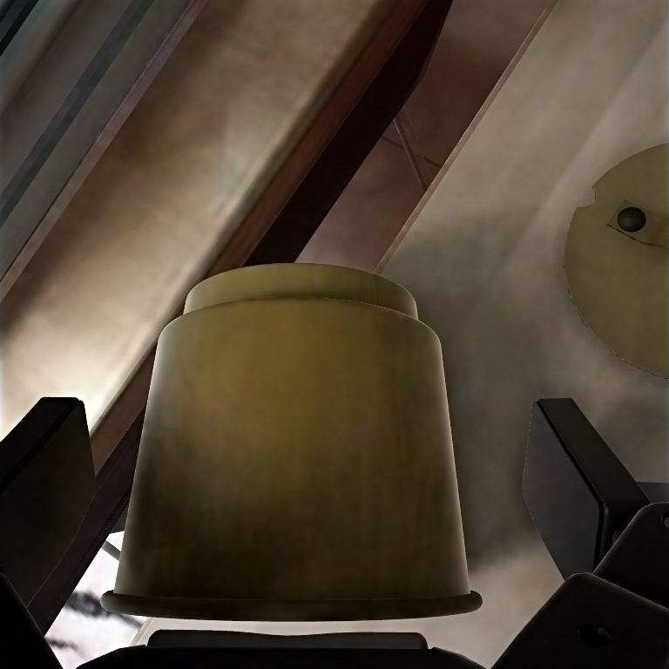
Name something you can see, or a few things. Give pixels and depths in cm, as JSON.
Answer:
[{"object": "olive brown cup", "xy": [260, 514], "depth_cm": 10.3}]

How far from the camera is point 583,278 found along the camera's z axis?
0.525 ft

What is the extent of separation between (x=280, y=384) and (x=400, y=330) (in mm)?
25

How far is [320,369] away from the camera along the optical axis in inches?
4.41

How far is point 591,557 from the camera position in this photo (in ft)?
0.328

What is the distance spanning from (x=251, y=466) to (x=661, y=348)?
100 mm

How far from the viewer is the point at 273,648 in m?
0.070

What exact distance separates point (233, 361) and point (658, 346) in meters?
0.098

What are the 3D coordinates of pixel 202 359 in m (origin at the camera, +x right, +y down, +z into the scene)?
(-0.023, 0.004, 0.117)

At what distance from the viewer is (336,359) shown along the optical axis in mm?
113

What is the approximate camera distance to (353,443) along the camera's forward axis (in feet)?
0.357

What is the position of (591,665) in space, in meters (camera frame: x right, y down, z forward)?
(0.023, 0.030, 0.060)

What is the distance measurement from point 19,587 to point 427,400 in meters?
0.072

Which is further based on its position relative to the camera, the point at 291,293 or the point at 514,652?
the point at 291,293

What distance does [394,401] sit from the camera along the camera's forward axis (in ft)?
0.378

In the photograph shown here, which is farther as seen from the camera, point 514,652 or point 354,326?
point 354,326

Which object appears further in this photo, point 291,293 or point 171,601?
point 291,293

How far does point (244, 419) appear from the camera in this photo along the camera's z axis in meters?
0.109
